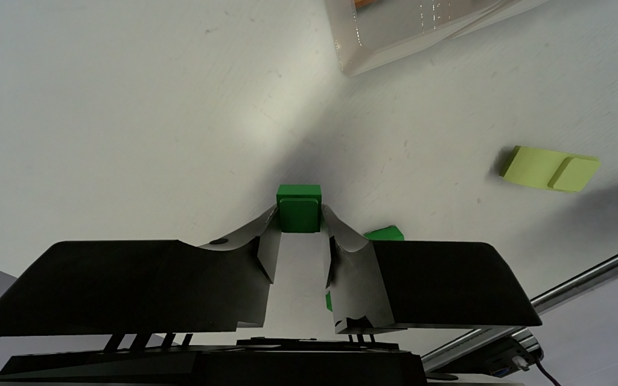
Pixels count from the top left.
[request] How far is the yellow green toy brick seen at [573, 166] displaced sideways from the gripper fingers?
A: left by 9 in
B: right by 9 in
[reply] B
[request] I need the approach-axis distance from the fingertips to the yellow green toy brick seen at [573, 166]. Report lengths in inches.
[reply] 1 in.
